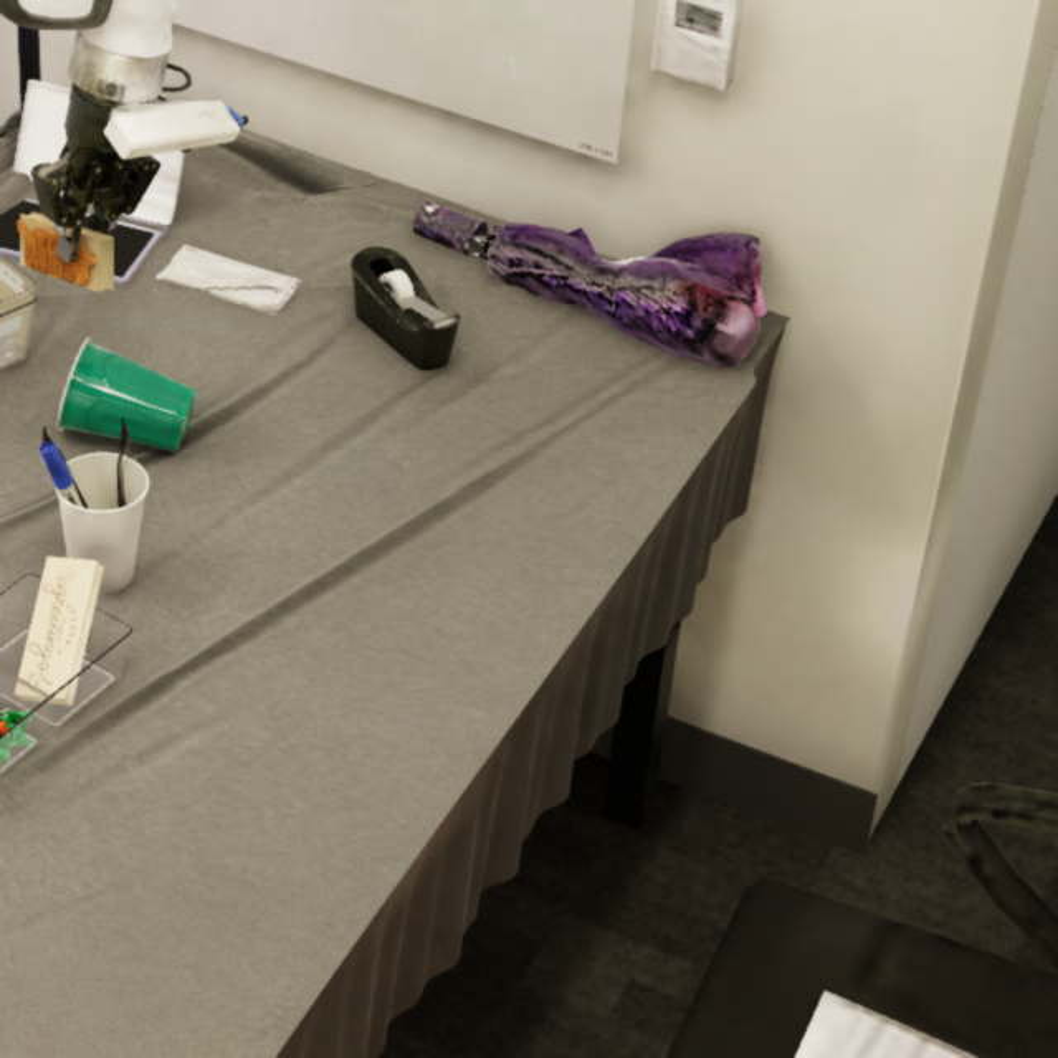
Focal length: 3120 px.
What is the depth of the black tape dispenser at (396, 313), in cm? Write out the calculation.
Actual size ≈ 7.1 cm
Edge pixels: (377, 334), (424, 286)
Size in the image = √((424 − 377)² + (334 − 286)²) = 67 px
Depth = focal length × actual size / size in the image = 3120 × 7.1 / 67 = 330.6 cm
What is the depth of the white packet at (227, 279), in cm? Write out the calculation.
Actual size ≈ 14.1 cm
Edge pixels: (170, 262), (289, 298)
Size in the image = √((289 − 170)² + (298 − 262)²) = 124 px
Depth = focal length × actual size / size in the image = 3120 × 14.1 / 124 = 354.8 cm
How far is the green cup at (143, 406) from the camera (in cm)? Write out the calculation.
Actual size ≈ 13.3 cm
Edge pixels: (67, 381), (189, 422)
Size in the image = √((189 − 67)² + (422 − 381)²) = 129 px
Depth = focal length × actual size / size in the image = 3120 × 13.3 / 129 = 321.7 cm
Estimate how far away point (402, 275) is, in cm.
329.1
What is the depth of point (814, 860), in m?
3.793
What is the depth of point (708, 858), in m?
3.781
